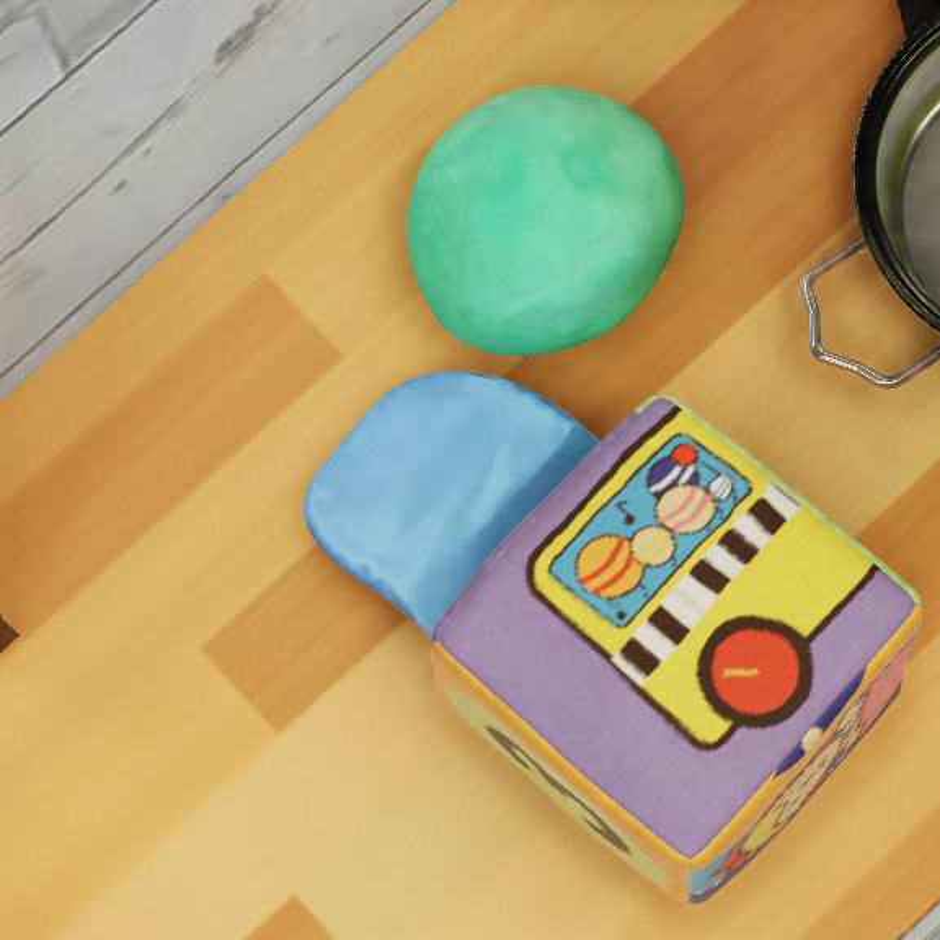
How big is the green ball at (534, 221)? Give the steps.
Actual span ≈ 6.8 cm
Endpoints: (418, 280), (672, 153)
Apparent span = √((672 - 418)² + (280 - 153)²) = 284 px
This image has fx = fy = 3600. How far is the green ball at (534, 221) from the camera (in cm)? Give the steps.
Depth = focal length × actual span / apparent span = 3600 × 6.8 / 284 = 86.2 cm
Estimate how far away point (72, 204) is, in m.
0.840
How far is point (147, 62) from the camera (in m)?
0.813
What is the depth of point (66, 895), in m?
0.863
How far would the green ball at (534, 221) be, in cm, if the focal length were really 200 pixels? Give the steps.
Depth = focal length × actual span / apparent span = 200 × 6.8 / 284 = 4.8 cm
